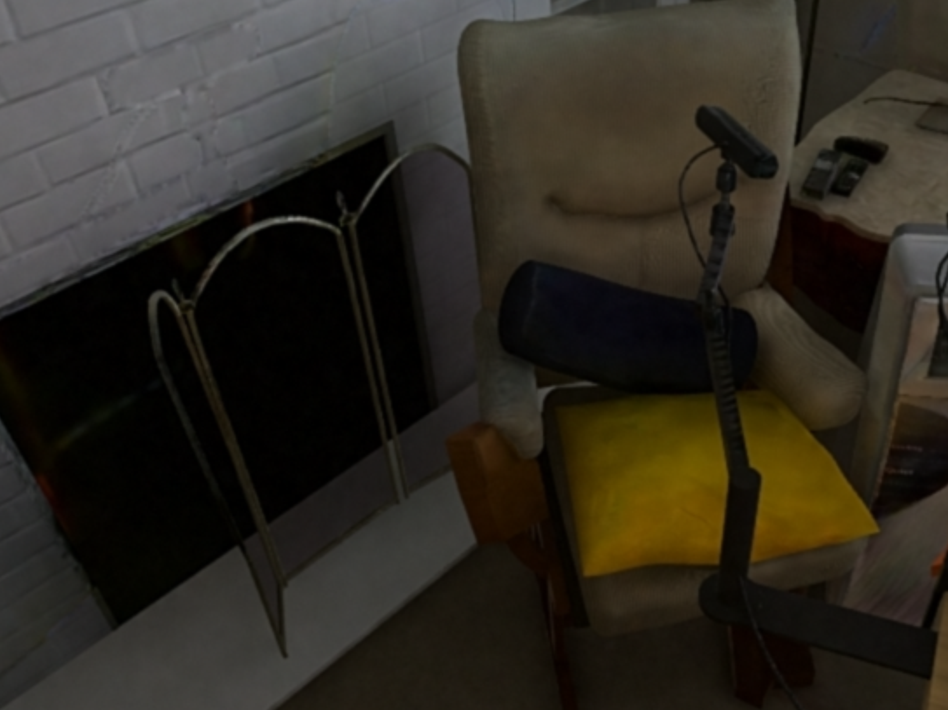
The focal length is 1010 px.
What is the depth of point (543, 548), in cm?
178.6
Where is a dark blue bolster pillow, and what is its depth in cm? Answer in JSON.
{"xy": [561, 332], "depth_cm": 164.0}
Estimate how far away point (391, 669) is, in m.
1.987
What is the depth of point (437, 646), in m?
2.020
